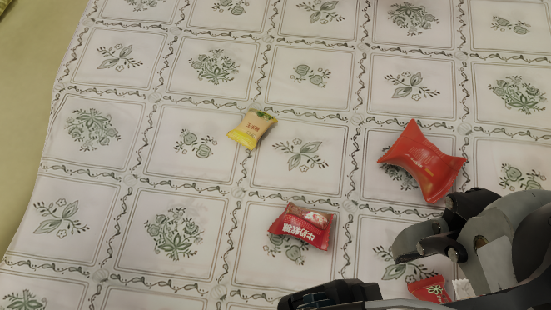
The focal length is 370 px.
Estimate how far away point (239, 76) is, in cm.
37.4
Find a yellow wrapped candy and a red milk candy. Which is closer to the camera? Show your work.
Yellow wrapped candy: pixel (247, 133), depth ≈ 34.7 cm
Red milk candy: pixel (302, 225), depth ≈ 30.5 cm
Compare the depths: 30.5 < 34.7
Answer: red milk candy
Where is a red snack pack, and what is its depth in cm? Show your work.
Pixel: (438, 180)
Opposite edges: (396, 140), (452, 184)
Size in pixels = sqrt((452 - 396)^2 + (184 - 140)^2) = 71 px
Physical size ≈ 6.1 cm
Distance from the camera = focal length * physical size / size in pixels = 370 * 6.1 / 71 = 31.8 cm
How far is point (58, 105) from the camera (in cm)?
36.6
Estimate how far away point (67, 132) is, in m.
0.351
